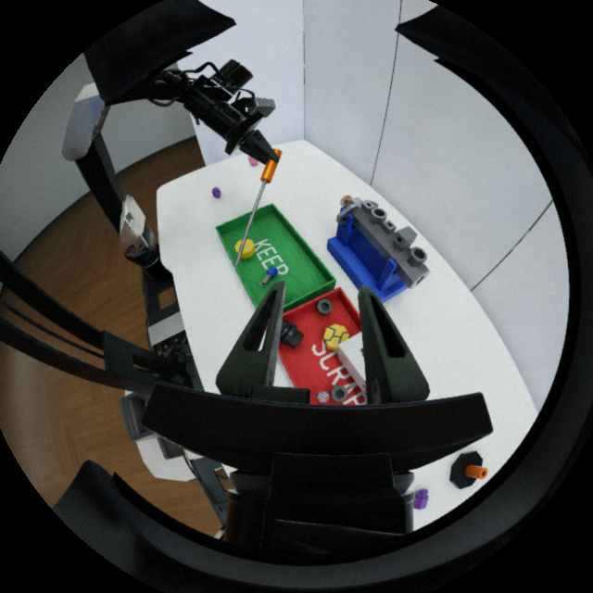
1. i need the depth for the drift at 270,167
It's roughly 34.8 centimetres from the lens.
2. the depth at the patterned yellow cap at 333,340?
Roughly 33.5 centimetres from the viewpoint.
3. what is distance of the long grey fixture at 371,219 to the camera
Roughly 33.2 centimetres.
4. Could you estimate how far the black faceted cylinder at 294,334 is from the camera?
The depth is 33.6 centimetres.
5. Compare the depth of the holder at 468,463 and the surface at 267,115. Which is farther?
It would be the surface at 267,115.
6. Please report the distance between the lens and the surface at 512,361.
31.8 centimetres from the camera.
